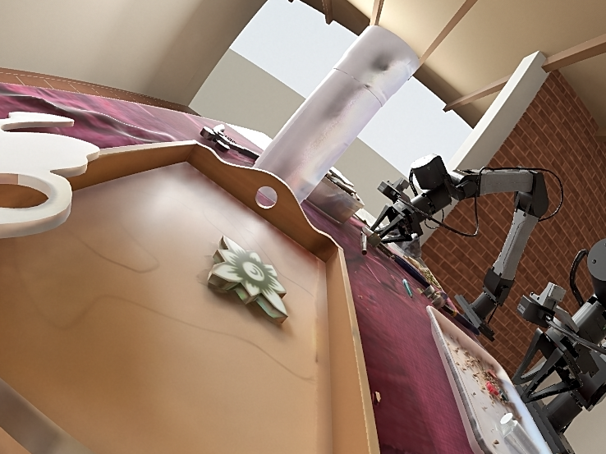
<question>I'm trying to tell which is farther from the camera, the surface at x=364, y=383 or the white cylinder near x=358, y=98.
1. the white cylinder near x=358, y=98
2. the surface at x=364, y=383</question>
<answer>1. the white cylinder near x=358, y=98</answer>
<question>I'm trying to tell which is farther from the camera, the wheeled tile nippers near x=218, y=137 or the plastic syringe near x=525, y=444.
1. the wheeled tile nippers
2. the plastic syringe</question>
<answer>1. the wheeled tile nippers</answer>
<question>I'm trying to tell which is farther from the camera, the surface at x=86, y=344 or the surface at x=454, y=171.
1. the surface at x=454, y=171
2. the surface at x=86, y=344</question>
<answer>1. the surface at x=454, y=171</answer>
<question>I'm trying to tell which is farther from the camera, the surface at x=533, y=214 or the surface at x=297, y=308.
1. the surface at x=297, y=308
2. the surface at x=533, y=214</question>
<answer>2. the surface at x=533, y=214</answer>
<question>I'm trying to tell which is farther from the camera, the surface at x=553, y=362 or the surface at x=74, y=249.
1. the surface at x=553, y=362
2. the surface at x=74, y=249</question>
<answer>1. the surface at x=553, y=362</answer>
<question>how far is the plastic syringe near x=525, y=444 from the white cylinder near x=358, y=98 in real life
1. 11.8in
2. 7.9in
3. 17.5in</question>
<answer>3. 17.5in</answer>
